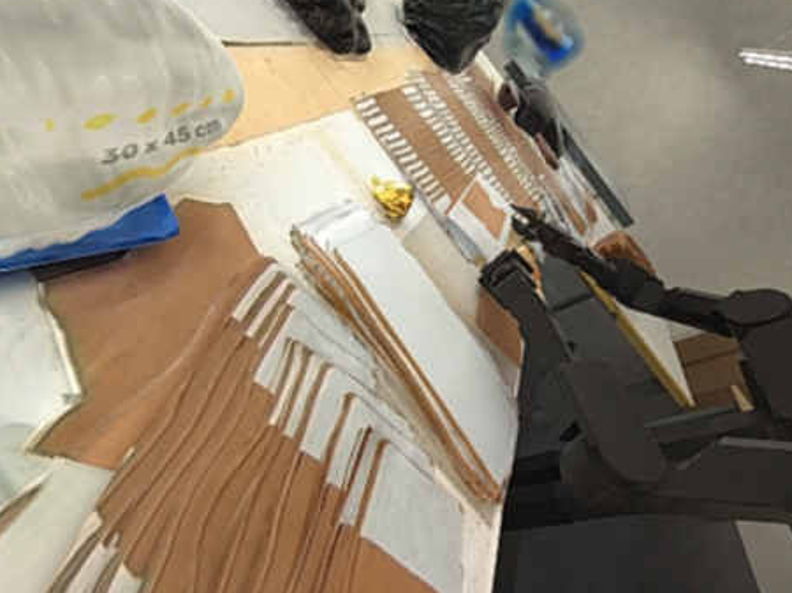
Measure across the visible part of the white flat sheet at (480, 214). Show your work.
True size: about 18.7 cm
Opposite edges: (459, 190), (506, 243)
Size in pixels = sqrt((506 - 459)^2 + (243 - 190)^2) = 71 px
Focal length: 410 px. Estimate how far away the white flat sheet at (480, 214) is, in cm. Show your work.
Distance from the camera = focal length * true size / size in pixels = 410 * 18.7 / 71 = 108.0 cm
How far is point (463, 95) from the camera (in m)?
1.622
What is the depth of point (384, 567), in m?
0.431
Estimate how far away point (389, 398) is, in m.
0.567
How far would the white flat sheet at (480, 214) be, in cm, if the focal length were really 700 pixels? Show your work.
Distance from the camera = focal length * true size / size in pixels = 700 * 18.7 / 71 = 184.4 cm
